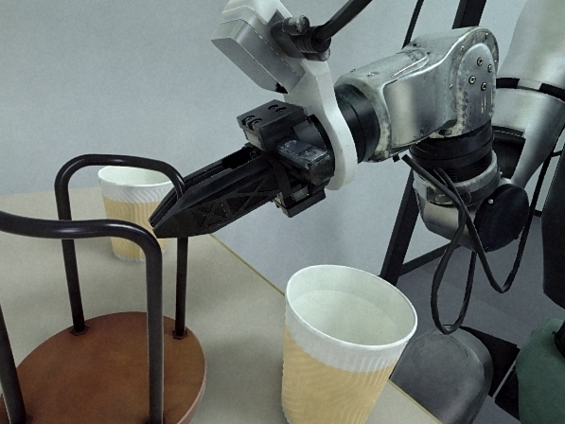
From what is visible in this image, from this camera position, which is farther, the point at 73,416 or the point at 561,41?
the point at 561,41

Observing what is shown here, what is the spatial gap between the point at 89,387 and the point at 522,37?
410mm

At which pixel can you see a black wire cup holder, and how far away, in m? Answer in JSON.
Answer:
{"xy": [144, 366], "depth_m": 0.201}

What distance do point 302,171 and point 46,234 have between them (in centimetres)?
10.6

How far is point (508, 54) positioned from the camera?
0.31 meters

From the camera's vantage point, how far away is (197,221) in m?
0.18

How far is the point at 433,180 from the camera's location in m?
0.26

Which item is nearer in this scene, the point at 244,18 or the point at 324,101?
the point at 244,18

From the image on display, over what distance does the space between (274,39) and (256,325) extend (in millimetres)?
215

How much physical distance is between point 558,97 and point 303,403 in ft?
1.02

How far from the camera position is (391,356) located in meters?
0.17

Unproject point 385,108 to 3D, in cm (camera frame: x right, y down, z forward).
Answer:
(6.0, -6.0, 20.0)

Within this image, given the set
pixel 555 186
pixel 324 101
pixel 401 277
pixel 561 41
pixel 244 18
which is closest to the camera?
pixel 244 18

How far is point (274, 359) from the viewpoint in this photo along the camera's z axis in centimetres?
25.3

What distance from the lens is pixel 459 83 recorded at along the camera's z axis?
22.8 cm

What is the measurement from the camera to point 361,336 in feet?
0.74

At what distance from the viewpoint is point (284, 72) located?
0.553 feet

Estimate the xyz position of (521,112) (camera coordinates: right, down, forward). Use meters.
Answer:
(0.204, -0.085, 0.295)
